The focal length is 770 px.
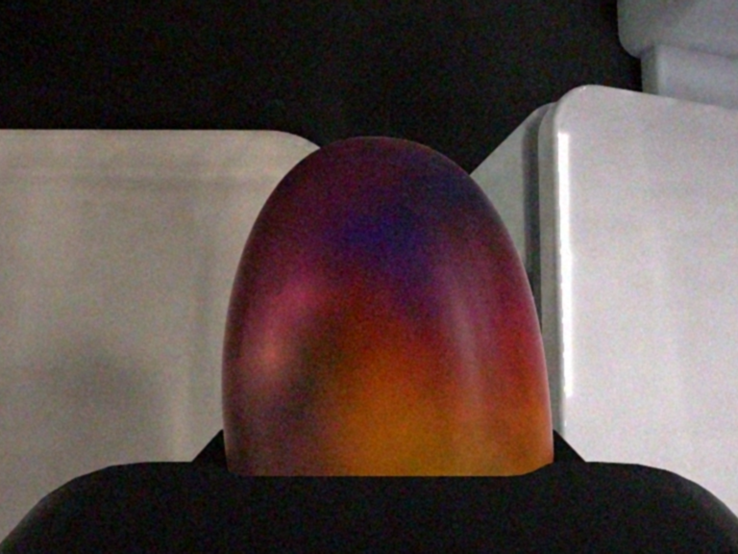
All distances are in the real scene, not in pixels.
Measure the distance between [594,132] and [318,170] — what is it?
12.2 centimetres

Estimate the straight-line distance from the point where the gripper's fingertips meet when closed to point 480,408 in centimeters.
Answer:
3.5

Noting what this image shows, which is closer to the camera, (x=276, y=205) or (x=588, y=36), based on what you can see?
(x=276, y=205)

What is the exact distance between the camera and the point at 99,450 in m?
0.263

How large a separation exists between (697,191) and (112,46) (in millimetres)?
221

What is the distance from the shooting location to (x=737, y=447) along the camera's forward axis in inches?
8.67

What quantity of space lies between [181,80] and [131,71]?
0.019 meters

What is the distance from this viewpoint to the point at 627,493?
42 millimetres

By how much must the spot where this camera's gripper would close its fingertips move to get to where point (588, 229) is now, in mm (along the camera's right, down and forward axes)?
(63, -49, 69)

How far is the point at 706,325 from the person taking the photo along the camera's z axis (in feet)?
0.747

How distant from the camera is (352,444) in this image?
126mm

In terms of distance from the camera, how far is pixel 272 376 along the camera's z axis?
0.130 metres

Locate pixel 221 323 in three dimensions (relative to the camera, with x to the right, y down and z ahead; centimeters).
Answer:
(-5.4, 1.7, 28.4)

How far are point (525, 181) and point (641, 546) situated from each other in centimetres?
21.4

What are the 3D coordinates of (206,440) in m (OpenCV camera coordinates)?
(-0.057, 0.057, 0.272)

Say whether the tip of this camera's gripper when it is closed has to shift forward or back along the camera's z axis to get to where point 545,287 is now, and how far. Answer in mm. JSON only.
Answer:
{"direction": "forward", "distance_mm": 69}

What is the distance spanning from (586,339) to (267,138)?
0.474 ft

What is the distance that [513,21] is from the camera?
0.352 meters

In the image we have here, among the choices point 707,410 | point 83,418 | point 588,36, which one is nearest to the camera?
point 707,410

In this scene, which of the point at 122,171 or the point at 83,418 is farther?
the point at 122,171

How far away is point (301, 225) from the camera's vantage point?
13.8cm

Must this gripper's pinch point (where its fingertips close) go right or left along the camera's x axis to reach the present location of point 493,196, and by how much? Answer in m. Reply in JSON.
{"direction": "right", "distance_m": 0.041}

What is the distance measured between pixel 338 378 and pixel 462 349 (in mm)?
21

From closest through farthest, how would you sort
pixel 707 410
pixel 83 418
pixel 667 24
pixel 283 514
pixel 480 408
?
pixel 283 514 → pixel 480 408 → pixel 707 410 → pixel 83 418 → pixel 667 24

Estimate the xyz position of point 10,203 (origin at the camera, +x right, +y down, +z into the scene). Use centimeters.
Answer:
(-12.7, -2.6, 27.5)

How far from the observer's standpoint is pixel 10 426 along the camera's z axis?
0.258 m

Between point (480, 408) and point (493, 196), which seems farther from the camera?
point (493, 196)
